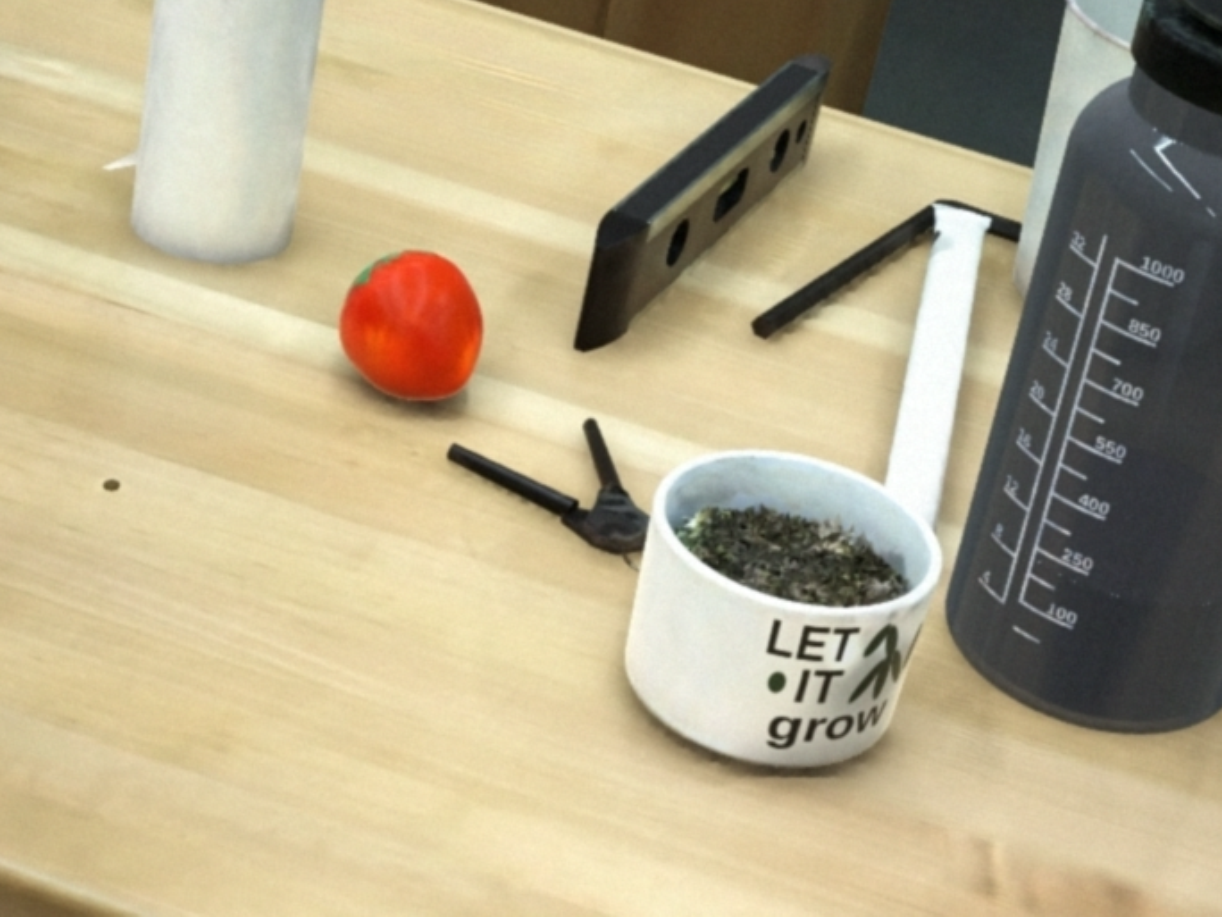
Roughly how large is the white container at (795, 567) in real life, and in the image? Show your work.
Physical size ≈ 7.7 cm
Edges: (639, 575), (916, 644)
Apparent size = √((916 − 639)² + (644 − 575)²) = 285 px
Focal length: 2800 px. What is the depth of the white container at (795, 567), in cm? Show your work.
Depth = focal length × physical size ÷ apparent size = 2800 × 7.7 ÷ 285 = 75.6 cm
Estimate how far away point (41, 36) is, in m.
1.068
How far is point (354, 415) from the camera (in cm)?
87.3
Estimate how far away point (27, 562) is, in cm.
76.7
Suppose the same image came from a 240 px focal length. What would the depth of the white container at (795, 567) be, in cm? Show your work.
Depth = focal length × physical size ÷ apparent size = 240 × 7.7 ÷ 285 = 6.5 cm
